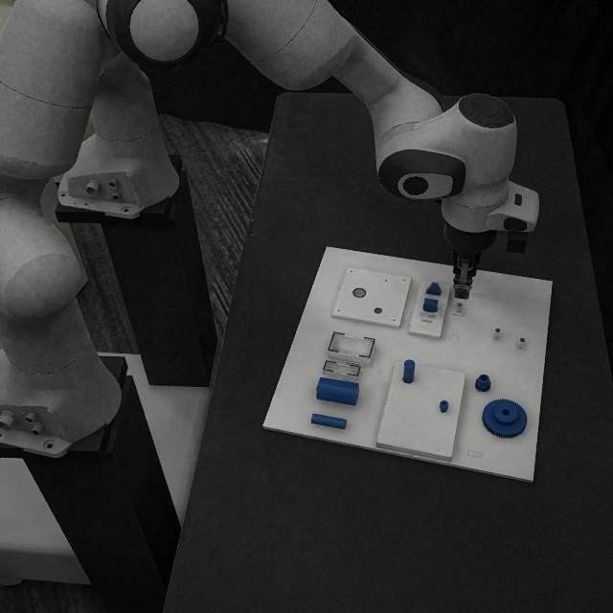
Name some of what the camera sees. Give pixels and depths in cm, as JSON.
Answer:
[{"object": "large blue cylinder", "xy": [332, 393], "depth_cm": 121.0}]

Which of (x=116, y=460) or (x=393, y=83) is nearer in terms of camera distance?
(x=393, y=83)

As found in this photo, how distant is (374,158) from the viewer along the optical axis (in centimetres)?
162.5

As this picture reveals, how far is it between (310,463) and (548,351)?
0.413 meters

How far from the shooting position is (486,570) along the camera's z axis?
1.058 metres

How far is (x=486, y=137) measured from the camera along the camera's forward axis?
40.27 inches

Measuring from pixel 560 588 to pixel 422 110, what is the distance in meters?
0.631

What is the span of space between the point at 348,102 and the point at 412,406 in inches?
31.37

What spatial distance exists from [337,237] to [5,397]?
627 millimetres

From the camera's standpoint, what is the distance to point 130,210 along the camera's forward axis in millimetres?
1509

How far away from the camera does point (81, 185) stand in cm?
151.0

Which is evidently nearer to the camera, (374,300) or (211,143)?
(374,300)

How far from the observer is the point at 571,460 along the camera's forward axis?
1.160 meters

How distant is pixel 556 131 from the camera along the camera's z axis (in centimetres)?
165.8

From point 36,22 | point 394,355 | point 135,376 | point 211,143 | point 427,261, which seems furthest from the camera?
point 211,143

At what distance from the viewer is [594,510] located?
3.635 ft

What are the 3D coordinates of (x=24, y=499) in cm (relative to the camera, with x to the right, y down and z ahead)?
(-58.9, 40.3, 174.3)

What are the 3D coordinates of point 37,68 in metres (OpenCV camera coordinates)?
(-0.273, -0.242, 0.849)
